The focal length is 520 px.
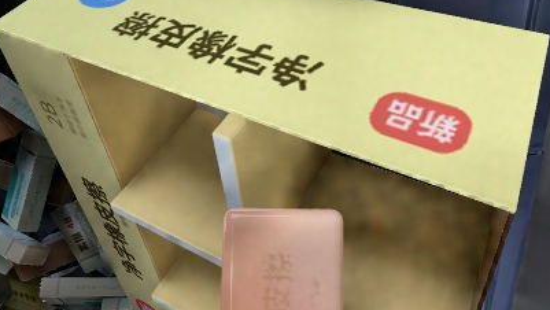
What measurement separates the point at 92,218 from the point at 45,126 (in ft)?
0.157

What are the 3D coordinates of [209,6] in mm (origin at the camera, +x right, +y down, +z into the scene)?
(-20, -45, 160)

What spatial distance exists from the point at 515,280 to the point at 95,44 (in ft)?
2.426

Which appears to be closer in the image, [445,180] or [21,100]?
[445,180]

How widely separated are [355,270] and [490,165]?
2.42 inches

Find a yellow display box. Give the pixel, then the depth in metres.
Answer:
(106, 85), 0.167 metres

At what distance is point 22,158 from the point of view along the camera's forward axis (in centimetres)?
29.7

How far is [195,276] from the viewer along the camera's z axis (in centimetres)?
22.2

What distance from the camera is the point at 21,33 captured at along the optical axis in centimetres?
15.8

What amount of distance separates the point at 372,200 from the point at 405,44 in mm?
56

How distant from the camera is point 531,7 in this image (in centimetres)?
49.0

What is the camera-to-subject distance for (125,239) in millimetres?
212

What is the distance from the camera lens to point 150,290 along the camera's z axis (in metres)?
0.234

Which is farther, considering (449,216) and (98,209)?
(98,209)

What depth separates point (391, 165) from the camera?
0.352 feet

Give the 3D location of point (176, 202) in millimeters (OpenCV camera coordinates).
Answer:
(-34, 16, 178)

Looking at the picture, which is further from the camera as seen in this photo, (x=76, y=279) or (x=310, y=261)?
(x=76, y=279)

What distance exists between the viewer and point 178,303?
214mm
